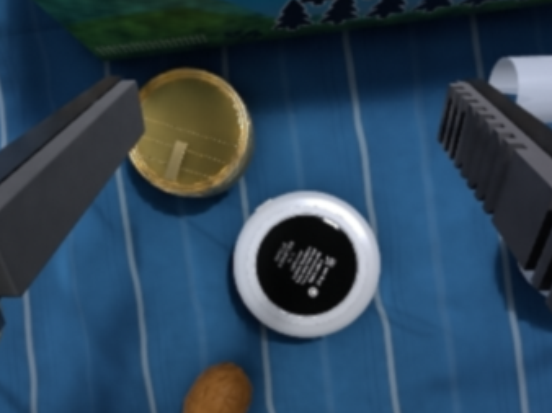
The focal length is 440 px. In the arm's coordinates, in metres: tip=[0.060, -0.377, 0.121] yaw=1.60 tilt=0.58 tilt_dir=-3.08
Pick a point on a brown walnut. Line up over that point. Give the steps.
Brown walnut: at (226, 405)
Spot straight below the gripper: (297, 178)
Offset right in the picture ≈ -0.033 m
Offset up in the picture ≈ -0.117 m
Picture right, in the arm's axes = (cos(yaw), sin(yaw)) = (cos(1.60), sin(1.60)) = (-0.029, 1.000)
Picture up, in the arm's axes = (-sin(yaw), cos(yaw)) = (-1.000, -0.029)
Move = offset right × picture right + offset up × picture up = -0.033 × (-0.029, 1.000) + (-0.117) × (-1.000, -0.029) = (0.118, -0.030) m
Goal = tip + move = (0.060, -0.377) + (0.118, -0.030) = (0.178, -0.407) m
Length of the move = √(0.118² + (-0.030)²) = 0.122 m
Already lined up (within 0.02 m)? 0.122 ≥ 0.02, so no
